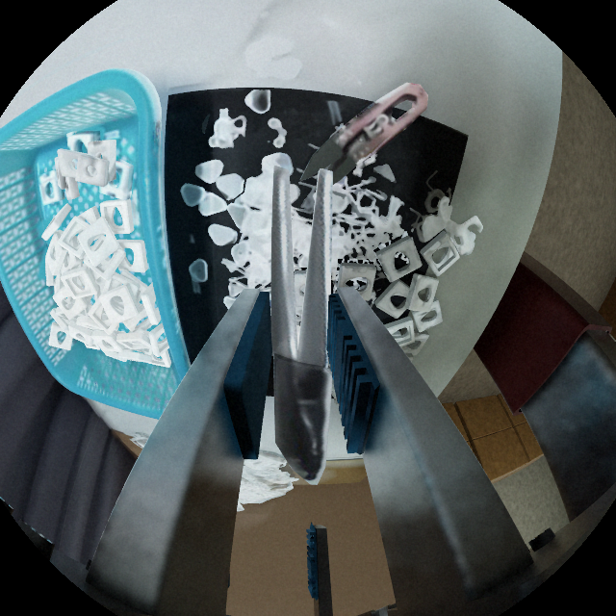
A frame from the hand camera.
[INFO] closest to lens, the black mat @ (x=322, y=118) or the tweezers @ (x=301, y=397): The tweezers.
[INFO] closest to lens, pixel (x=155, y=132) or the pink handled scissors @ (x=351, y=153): Pixel (x=155, y=132).
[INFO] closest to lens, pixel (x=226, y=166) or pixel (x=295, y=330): Pixel (x=295, y=330).
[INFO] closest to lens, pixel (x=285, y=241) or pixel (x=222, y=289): Pixel (x=285, y=241).
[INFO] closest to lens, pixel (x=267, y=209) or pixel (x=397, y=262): Pixel (x=267, y=209).
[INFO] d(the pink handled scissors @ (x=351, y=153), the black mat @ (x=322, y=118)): 3.0 cm.
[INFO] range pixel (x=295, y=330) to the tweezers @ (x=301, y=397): 2.9 cm.
